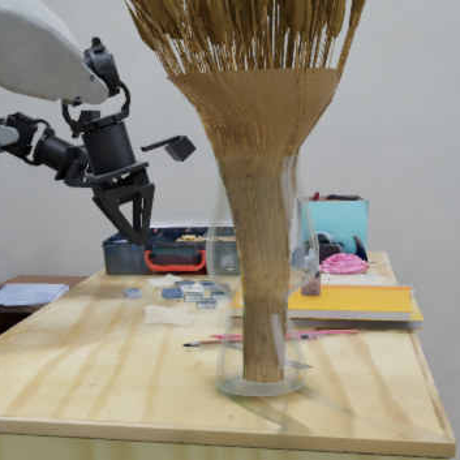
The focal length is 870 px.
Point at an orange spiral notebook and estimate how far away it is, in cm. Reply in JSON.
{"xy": [338, 295], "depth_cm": 98.4}
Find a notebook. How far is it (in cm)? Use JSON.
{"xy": [300, 322], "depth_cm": 92.9}
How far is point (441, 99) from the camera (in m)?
1.91
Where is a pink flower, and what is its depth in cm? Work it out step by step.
Pixel: (351, 261)
Edge pixels: (321, 263), (368, 263)
Size in pixels = 368 − 321 = 47 px
Physical size ≈ 6.4 cm
Depth = focal length × physical size / size in pixels = 870 × 6.4 / 47 = 118.5 cm
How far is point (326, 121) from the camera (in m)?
1.99
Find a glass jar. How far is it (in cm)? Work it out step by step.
Pixel: (263, 254)
Edge pixels: (257, 160), (269, 395)
Size in pixels = √((269 − 257)² + (395 − 160)²) = 235 px
Physical size ≈ 18.7 cm
Depth = focal length × physical size / size in pixels = 870 × 18.7 / 235 = 69.2 cm
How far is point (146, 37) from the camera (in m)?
0.66
